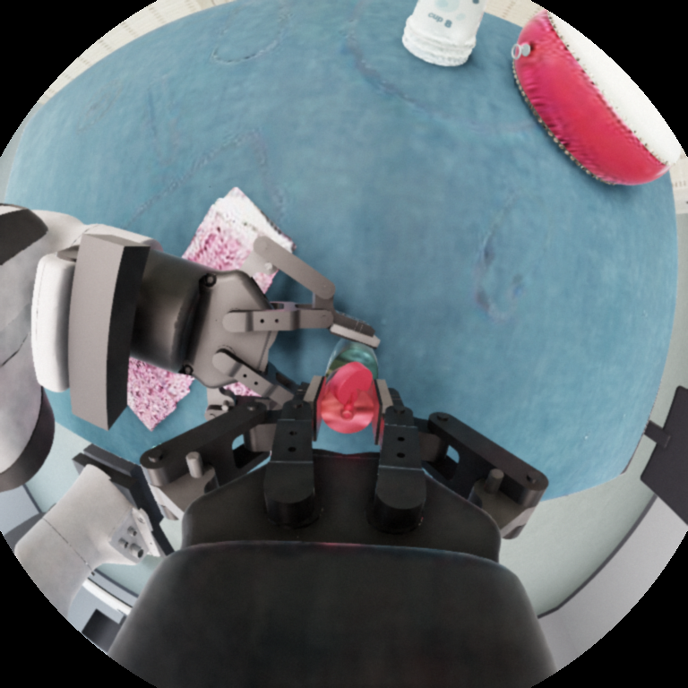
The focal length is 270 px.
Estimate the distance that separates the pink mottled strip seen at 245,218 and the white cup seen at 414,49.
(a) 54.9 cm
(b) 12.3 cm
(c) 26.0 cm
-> c
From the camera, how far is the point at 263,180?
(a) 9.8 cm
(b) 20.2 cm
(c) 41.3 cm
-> b
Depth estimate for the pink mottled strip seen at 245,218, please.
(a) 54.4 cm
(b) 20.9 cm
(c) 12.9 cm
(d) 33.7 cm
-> b
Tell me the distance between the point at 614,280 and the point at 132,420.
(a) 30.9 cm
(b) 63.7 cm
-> b
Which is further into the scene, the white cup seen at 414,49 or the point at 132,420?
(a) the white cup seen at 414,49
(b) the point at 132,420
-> b
